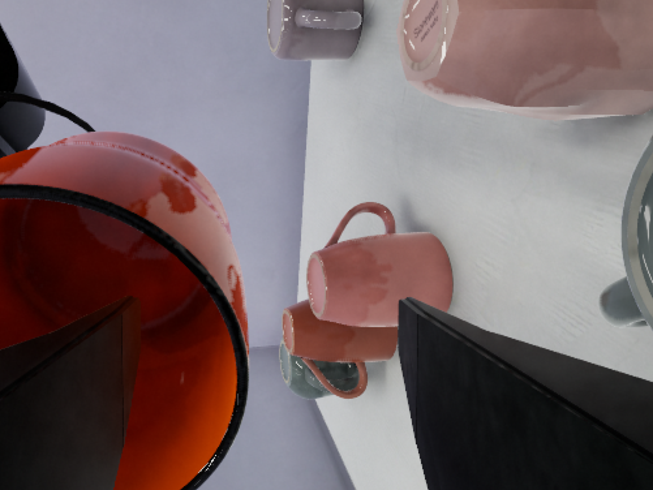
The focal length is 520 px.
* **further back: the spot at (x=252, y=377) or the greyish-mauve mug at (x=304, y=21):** the spot at (x=252, y=377)
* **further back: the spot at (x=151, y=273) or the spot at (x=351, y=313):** the spot at (x=351, y=313)
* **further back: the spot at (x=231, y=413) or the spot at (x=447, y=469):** the spot at (x=231, y=413)
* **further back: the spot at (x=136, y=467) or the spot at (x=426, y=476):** the spot at (x=136, y=467)
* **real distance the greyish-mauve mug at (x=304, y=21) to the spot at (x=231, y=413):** 49.7 centimetres
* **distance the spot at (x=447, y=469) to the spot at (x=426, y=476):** 1.1 centimetres
